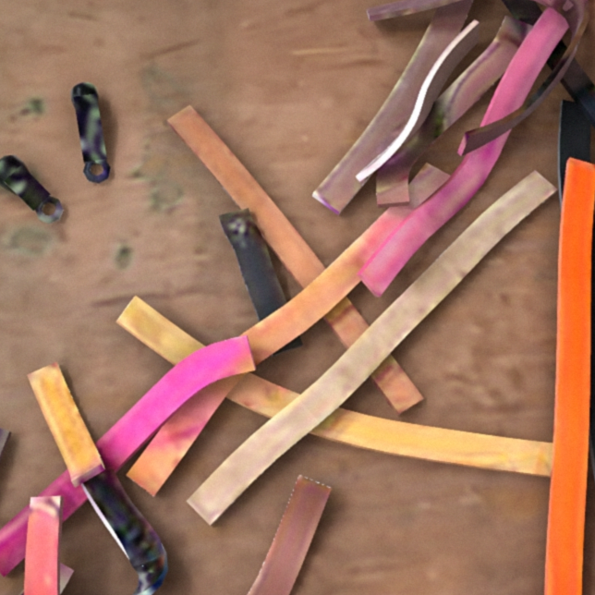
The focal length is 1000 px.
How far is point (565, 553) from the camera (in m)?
0.25
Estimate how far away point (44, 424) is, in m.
0.27
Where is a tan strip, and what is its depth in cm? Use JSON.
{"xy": [501, 455], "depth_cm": 26.3}
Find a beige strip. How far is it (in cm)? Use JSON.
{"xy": [399, 319], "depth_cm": 27.6}
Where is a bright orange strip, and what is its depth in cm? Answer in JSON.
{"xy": [576, 173], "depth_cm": 29.1}
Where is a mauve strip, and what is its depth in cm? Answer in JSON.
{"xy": [407, 155], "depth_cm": 29.8}
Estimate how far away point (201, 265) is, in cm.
28.7
